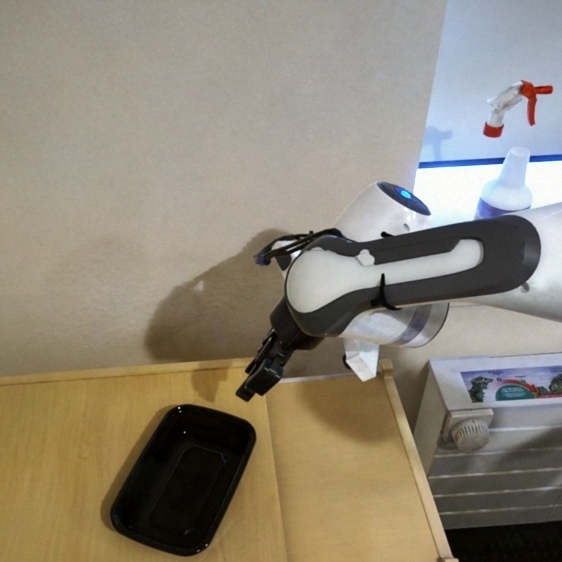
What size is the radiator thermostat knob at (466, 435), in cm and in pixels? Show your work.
Actual size ≈ 6.2 cm
Edge pixels: (454, 440), (488, 428)
Size in pixels = sqrt((488 - 454)^2 + (440 - 428)^2) = 36 px
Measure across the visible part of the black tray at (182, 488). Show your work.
Actual size ≈ 14.7 cm
Edge pixels: (139, 455), (231, 501)
Size in pixels = sqrt((231 - 139)^2 + (501 - 455)^2) = 103 px
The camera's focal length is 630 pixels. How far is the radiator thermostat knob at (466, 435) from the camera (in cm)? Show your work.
Distance from the camera = focal length * actual size / size in pixels = 630 * 6.2 / 36 = 108.5 cm
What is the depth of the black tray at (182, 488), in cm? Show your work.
Distance from the camera = focal length * actual size / size in pixels = 630 * 14.7 / 103 = 89.9 cm
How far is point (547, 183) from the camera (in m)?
1.377
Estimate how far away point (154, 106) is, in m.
0.856
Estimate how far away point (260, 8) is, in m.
0.782
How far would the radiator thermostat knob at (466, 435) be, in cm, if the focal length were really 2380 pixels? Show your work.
Distance from the camera = focal length * actual size / size in pixels = 2380 * 6.2 / 36 = 409.9 cm
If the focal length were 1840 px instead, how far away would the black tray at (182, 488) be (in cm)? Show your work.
Distance from the camera = focal length * actual size / size in pixels = 1840 * 14.7 / 103 = 262.6 cm
